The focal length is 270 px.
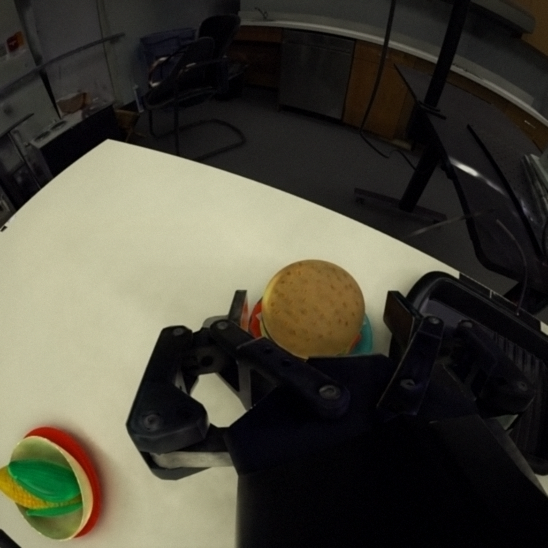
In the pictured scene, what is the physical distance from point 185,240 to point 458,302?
0.285m

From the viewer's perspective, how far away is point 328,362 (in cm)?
9.5

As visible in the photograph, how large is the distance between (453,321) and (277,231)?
205mm

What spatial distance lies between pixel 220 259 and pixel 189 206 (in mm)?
90

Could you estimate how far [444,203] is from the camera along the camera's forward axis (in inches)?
63.16

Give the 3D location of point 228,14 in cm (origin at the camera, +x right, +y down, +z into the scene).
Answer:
(-29.4, -168.4, 117.2)

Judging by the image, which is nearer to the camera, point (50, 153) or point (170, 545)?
point (170, 545)

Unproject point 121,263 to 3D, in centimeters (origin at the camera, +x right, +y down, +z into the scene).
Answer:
(-15.8, -1.1, 25.0)

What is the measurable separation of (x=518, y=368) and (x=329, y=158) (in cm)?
193.7

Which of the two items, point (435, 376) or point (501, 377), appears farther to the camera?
point (435, 376)

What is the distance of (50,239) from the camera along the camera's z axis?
10.44 inches

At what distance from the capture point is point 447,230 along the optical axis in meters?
1.446

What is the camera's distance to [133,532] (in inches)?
4.53

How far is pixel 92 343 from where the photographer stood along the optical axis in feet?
0.656

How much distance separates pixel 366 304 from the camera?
0.237 m

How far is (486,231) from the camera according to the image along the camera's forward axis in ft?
0.892

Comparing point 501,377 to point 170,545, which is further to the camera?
point 170,545
